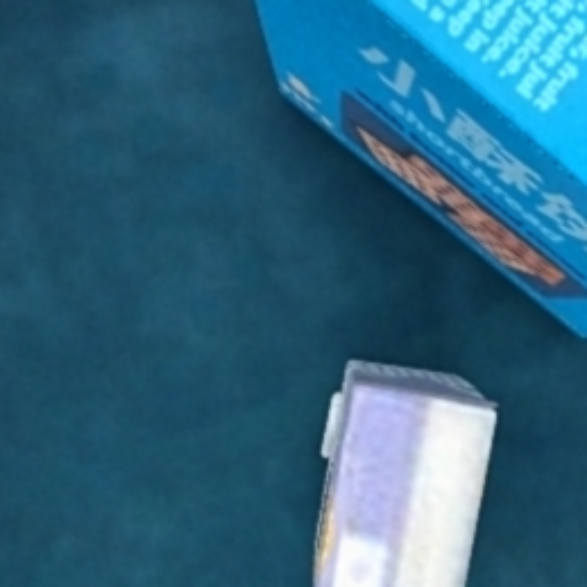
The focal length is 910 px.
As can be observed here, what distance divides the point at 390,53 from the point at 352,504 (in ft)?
0.389

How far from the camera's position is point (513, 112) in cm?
16.1

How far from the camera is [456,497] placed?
0.780 feet

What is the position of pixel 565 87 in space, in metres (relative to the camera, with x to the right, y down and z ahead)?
(0.048, -0.036, 0.161)

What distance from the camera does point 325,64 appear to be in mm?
232

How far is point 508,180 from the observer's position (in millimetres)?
198

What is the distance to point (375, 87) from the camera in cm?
21.5

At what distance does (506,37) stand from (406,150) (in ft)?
0.297

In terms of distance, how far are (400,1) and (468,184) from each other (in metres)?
0.078

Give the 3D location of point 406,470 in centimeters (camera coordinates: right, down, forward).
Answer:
(3.0, 4.7, 23.9)

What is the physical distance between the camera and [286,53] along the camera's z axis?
25.5 centimetres

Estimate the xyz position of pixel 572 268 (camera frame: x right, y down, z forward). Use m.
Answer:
(0.071, -0.006, 0.229)

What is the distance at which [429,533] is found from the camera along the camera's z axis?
0.238 m

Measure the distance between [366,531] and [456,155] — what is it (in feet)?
0.333

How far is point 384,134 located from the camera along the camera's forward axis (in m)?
0.256

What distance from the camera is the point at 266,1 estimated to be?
0.219 metres

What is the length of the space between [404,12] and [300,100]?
148 millimetres
